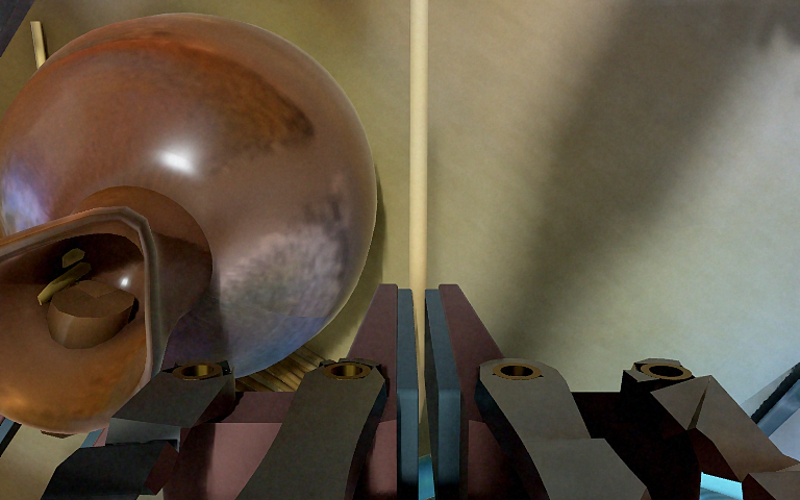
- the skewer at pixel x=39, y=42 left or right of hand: left
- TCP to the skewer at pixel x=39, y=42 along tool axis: 0.19 metres
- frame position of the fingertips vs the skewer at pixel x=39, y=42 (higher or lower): lower
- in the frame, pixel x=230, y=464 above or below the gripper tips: below
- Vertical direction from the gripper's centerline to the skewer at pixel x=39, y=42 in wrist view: up
